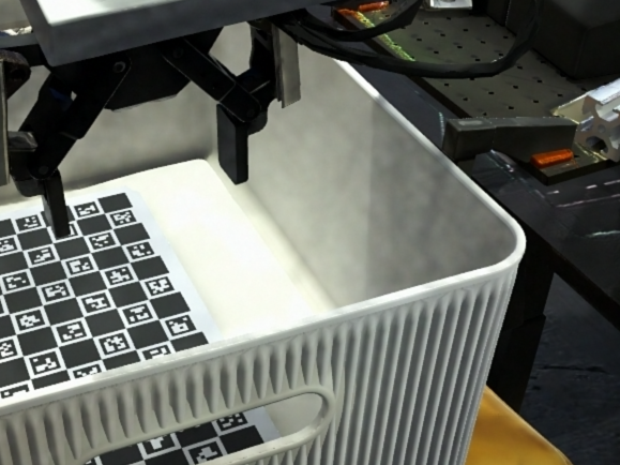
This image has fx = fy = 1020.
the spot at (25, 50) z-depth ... 40.4 centimeters
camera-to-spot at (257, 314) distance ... 61.2 centimeters
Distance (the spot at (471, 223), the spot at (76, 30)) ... 20.8 centimeters
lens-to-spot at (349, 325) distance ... 37.8 centimeters
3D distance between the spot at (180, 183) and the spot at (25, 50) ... 31.7 centimeters
